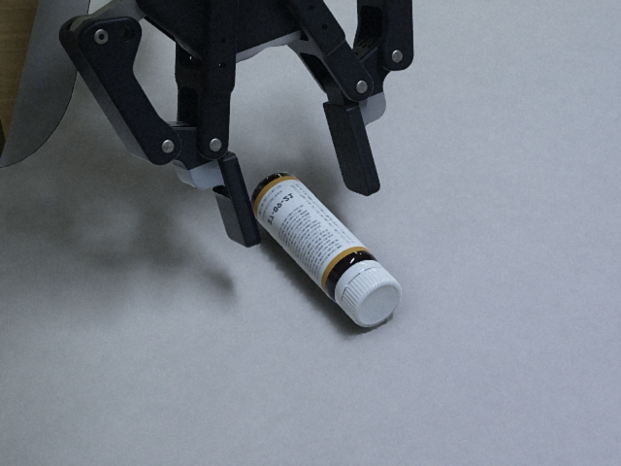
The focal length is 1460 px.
Q: the white bottle seen at (301, 230) how wide
I need it in cm. Just the number.
A: 2.4
Q: Depth reading at the white bottle seen at (301, 230), in cm? Just the number.
A: 58.3
